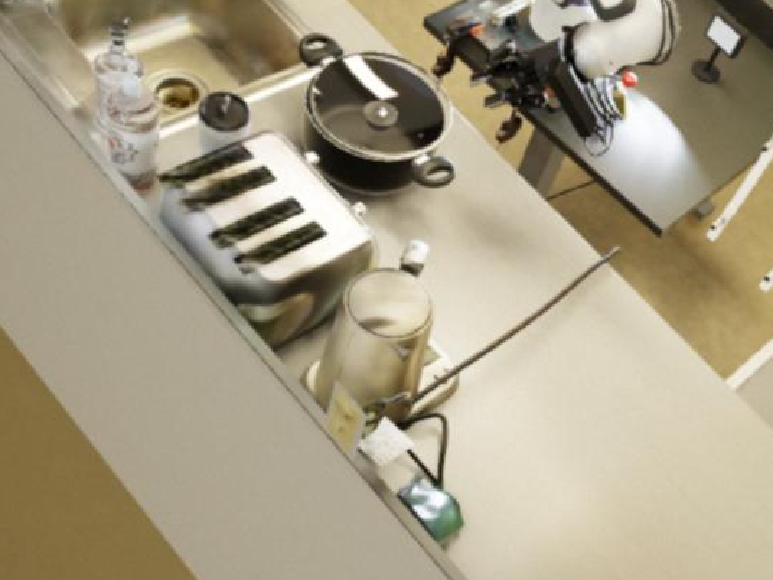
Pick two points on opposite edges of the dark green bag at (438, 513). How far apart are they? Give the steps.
True size ≈ 10.2 cm
Edges: (408, 483), (457, 532)
Apparent size = sqrt((457 - 408)^2 + (532 - 483)^2) = 69 px
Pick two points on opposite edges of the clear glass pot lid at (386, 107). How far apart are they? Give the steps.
True size ≈ 24.9 cm
Edges: (310, 88), (451, 123)
Apparent size = sqrt((451 - 310)^2 + (123 - 88)^2) = 145 px
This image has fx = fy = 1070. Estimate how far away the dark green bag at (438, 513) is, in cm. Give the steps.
Distance = focal length * true size / apparent size = 1070 * 10.2 / 69 = 158.2 cm
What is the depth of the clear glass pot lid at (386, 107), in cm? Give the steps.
Distance = focal length * true size / apparent size = 1070 * 24.9 / 145 = 183.7 cm
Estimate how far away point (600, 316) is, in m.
1.883
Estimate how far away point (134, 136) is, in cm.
163.4
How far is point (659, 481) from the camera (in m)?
1.730
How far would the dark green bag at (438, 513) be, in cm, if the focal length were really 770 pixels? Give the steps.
Distance = focal length * true size / apparent size = 770 * 10.2 / 69 = 113.8 cm
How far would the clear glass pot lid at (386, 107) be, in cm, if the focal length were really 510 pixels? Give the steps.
Distance = focal length * true size / apparent size = 510 * 24.9 / 145 = 87.6 cm
